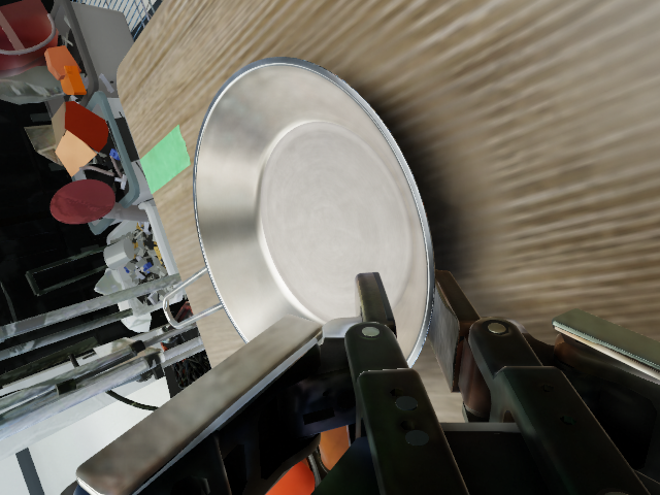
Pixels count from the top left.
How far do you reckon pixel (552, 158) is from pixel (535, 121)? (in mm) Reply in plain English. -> Pixel (535, 121) lies at a distance from pixel (552, 158) of about 12 mm.
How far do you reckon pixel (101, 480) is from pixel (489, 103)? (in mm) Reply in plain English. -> Pixel (489, 103) lies at a distance from pixel (101, 480) of about 138 mm.
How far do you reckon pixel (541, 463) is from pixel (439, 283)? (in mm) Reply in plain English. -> Pixel (439, 283) lies at a distance from pixel (541, 463) of about 77 mm.
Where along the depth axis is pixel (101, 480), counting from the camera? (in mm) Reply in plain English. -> The camera is separated from pixel (101, 480) by 74 mm.
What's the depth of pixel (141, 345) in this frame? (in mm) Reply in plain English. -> From where the picture was taken, pixel (141, 345) is about 1171 mm away.
